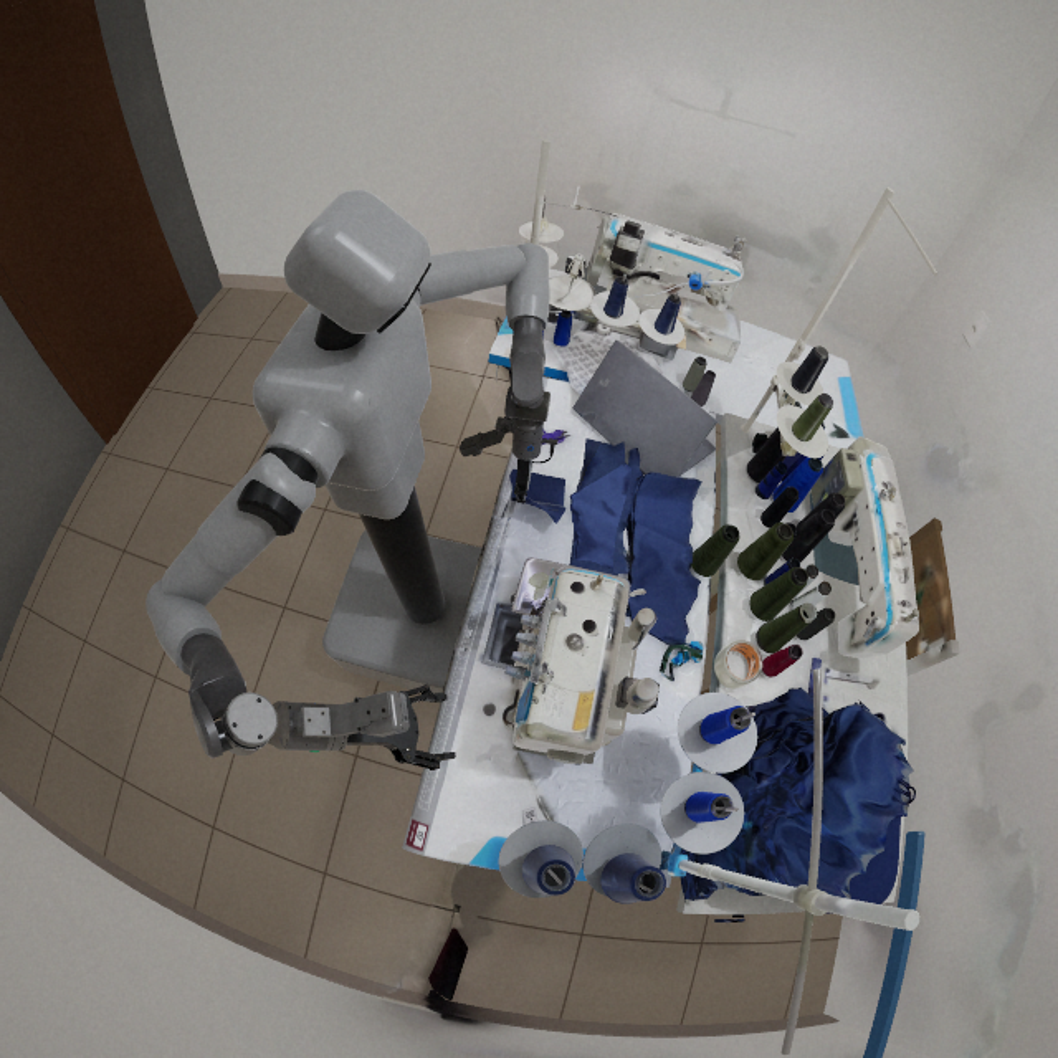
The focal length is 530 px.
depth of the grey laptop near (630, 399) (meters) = 1.26
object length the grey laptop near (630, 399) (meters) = 0.35
